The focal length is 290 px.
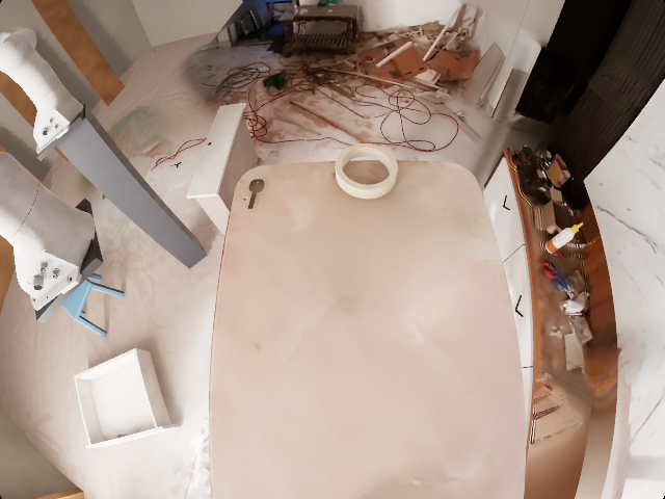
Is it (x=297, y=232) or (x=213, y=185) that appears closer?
(x=297, y=232)

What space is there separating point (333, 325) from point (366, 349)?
49 mm

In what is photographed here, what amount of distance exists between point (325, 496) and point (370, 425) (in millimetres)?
106

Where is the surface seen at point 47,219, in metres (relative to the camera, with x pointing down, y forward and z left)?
(-0.046, 0.282, 0.443)

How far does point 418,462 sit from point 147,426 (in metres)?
1.62

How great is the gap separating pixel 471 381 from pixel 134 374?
1.75 metres

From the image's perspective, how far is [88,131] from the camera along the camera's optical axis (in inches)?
24.96

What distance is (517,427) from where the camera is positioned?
0.26m

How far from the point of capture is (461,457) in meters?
0.25

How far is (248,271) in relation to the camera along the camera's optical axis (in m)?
0.36

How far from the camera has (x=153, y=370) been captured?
1284mm

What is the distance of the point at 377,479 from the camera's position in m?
0.25

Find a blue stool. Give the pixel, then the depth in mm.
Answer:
(73, 308), 1168 mm

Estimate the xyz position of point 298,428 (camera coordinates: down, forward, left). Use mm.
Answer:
(206, 282, 39)

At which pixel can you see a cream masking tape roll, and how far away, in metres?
(389, 161), 0.411 metres

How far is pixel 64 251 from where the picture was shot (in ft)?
1.05

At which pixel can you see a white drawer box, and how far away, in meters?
[131,402], 1.199 meters

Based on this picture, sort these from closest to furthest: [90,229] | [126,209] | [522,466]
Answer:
[522,466] < [90,229] < [126,209]

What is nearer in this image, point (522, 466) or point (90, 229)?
point (522, 466)

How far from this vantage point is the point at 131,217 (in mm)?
1014
